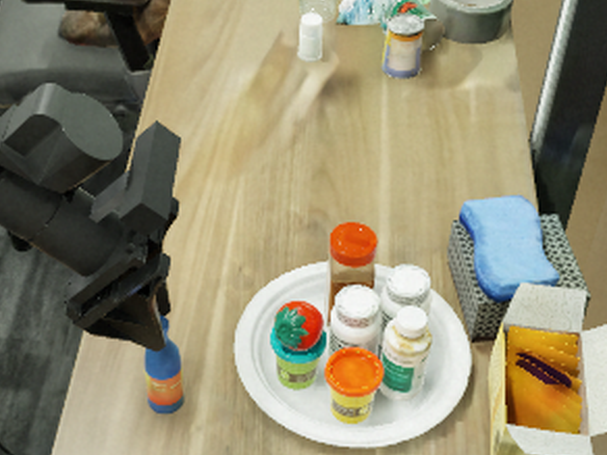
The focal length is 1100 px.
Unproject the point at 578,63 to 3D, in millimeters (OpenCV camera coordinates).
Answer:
(301, -179, 1212)

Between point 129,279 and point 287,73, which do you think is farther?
point 287,73

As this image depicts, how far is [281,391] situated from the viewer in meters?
1.013

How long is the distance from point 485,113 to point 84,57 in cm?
119.2

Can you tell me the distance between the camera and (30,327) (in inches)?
95.47

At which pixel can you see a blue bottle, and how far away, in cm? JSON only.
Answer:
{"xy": [161, 387], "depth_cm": 96.2}

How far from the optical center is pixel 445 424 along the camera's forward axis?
39.20 inches

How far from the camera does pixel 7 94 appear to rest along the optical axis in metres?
2.231

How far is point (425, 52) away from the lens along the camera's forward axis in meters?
1.394

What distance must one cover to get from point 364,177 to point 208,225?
0.186 meters

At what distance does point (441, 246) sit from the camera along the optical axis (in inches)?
45.41

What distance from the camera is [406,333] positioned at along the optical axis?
95.2 cm

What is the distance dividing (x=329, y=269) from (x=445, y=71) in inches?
17.29

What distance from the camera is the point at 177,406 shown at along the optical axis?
99.0 cm

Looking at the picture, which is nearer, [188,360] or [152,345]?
[152,345]

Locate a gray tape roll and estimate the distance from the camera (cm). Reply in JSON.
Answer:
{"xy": [487, 15], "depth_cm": 138.0}

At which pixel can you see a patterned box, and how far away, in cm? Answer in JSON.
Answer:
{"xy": [474, 310], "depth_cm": 103.3}

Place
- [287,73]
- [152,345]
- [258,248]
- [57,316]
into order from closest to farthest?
1. [152,345]
2. [258,248]
3. [287,73]
4. [57,316]

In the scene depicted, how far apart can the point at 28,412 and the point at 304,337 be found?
1.455 meters

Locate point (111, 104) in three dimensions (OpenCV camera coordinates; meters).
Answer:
(-0.401, -0.256, 2.283)
